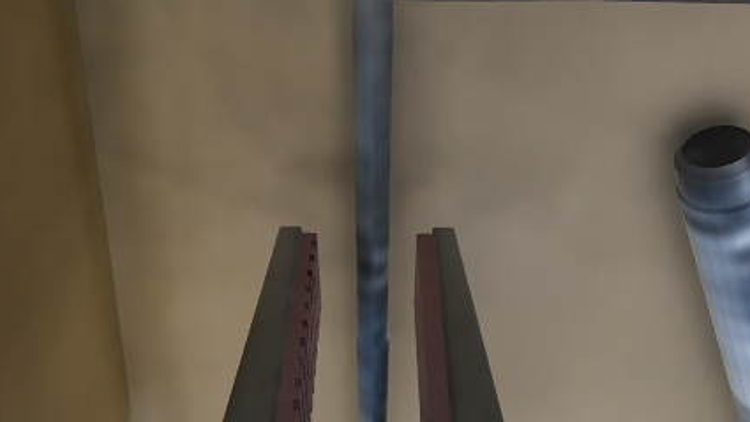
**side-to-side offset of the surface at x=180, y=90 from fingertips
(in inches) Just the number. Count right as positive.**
-1.5

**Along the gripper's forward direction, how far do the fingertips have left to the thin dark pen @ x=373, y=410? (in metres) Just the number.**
0.017

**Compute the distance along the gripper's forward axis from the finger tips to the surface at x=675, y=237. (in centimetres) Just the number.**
2.5

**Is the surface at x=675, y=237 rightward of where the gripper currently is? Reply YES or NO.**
YES

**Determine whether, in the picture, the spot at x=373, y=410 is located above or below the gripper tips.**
below

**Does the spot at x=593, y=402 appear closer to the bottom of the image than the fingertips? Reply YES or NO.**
YES

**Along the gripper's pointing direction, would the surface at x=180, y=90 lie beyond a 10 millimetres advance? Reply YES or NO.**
YES

